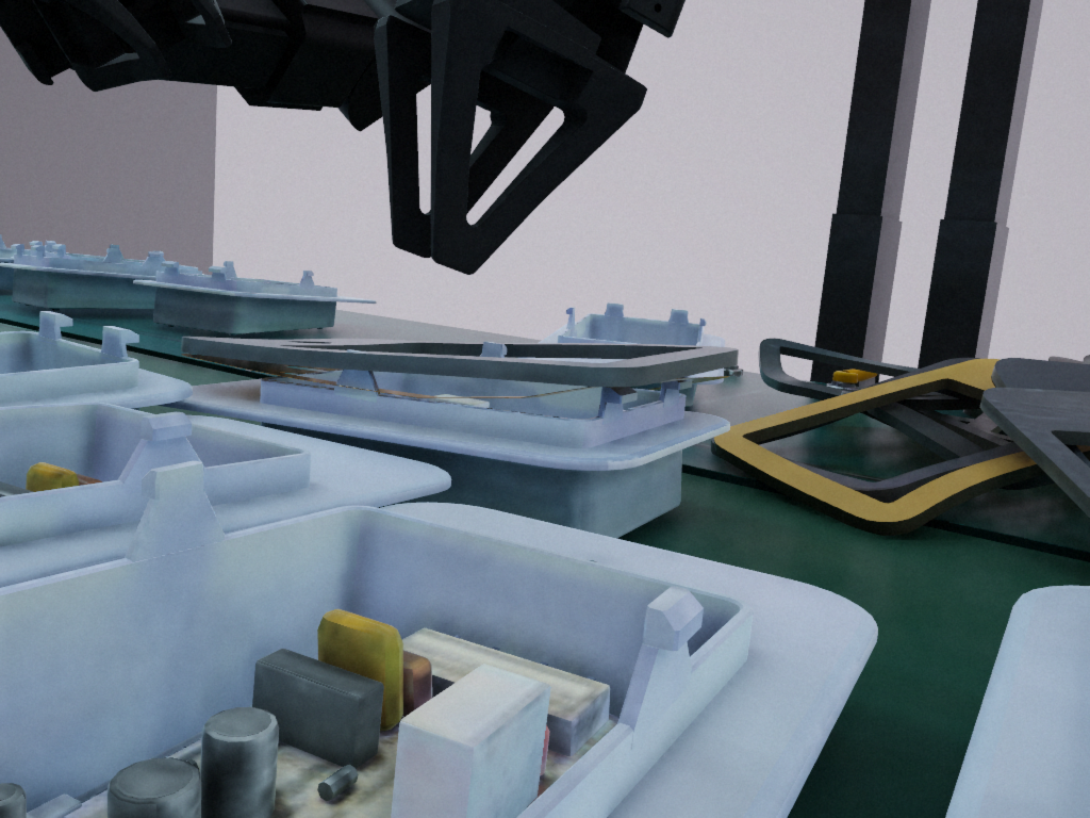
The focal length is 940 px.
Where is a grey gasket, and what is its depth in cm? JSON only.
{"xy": [650, 357], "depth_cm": 26.5}
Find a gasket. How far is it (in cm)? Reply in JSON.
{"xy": [774, 367], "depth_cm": 53.6}
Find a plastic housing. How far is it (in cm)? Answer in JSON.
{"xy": [112, 289], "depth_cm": 70.4}
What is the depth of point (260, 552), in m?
0.15
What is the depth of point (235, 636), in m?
0.15
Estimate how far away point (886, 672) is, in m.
0.20
